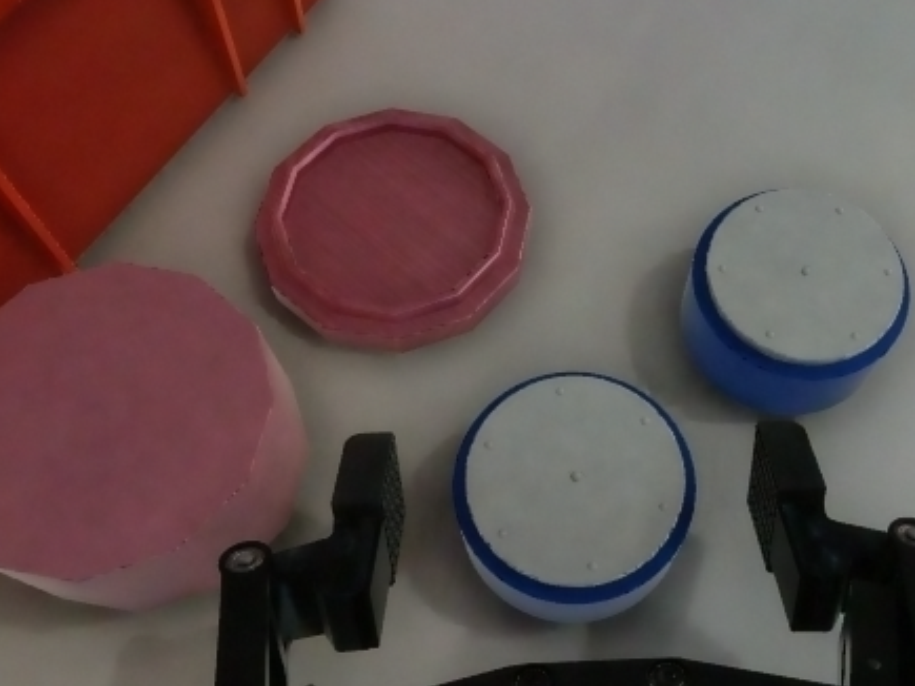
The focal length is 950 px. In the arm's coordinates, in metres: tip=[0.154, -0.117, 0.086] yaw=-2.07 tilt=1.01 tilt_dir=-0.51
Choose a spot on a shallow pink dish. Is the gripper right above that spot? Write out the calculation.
Shallow pink dish: at (369, 270)
Going straight down, the gripper lands at: (577, 489)
Gap right in the picture ≈ -0.043 m
Gap up in the picture ≈ 0.055 m
Picture right, in the arm's axes = (cos(yaw), sin(yaw)) = (cos(-2.07), sin(-2.07)) = (-0.479, -0.878)
Picture up, in the arm's axes = (-sin(yaw), cos(yaw)) = (0.878, -0.479)
Move = gap right × picture right + gap up × picture up = -0.043 × (-0.479, -0.878) + 0.055 × (0.878, -0.479) = (0.069, 0.011) m
Goal = tip + move = (0.154, -0.117) + (0.069, 0.011) = (0.223, -0.106) m
Length of the move = √(0.069² + 0.011²) = 0.070 m
Lined up (within 0.02 m)? 0.070 ≥ 0.02, so no
